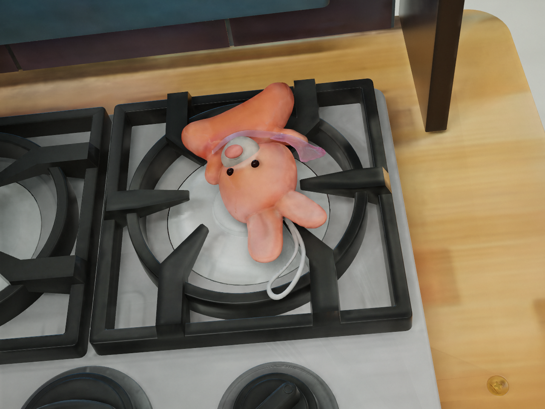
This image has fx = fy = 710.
From where the camera stands, is the spot at (216, 77) or the small pink plush rabbit located at (256, 137) closer?
the small pink plush rabbit located at (256, 137)

Kindly provide the distance between the small pink plush rabbit located at (256, 137) and the spot at (64, 84). Answer in centimetres.
15.8 cm

Identify the one closer to the camera: the spot at (340, 252) or the spot at (159, 187).
the spot at (340, 252)

